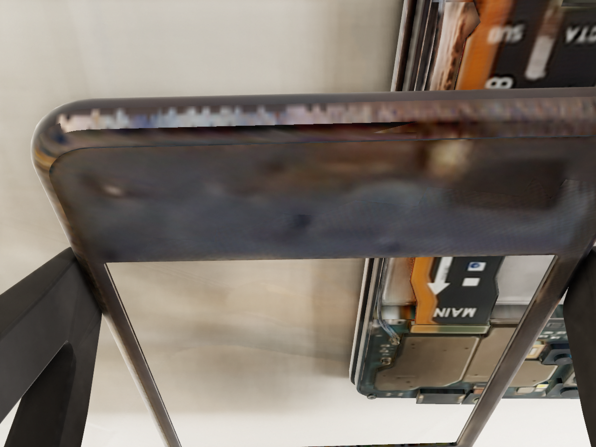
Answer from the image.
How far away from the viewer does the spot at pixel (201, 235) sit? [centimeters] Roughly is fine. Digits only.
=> 10
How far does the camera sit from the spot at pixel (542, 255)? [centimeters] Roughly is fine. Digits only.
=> 15
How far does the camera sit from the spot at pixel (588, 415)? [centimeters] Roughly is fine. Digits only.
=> 11
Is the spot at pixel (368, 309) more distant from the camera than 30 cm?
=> No
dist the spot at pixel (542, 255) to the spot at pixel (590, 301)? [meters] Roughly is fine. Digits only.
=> 0.05
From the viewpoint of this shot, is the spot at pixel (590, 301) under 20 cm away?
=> Yes
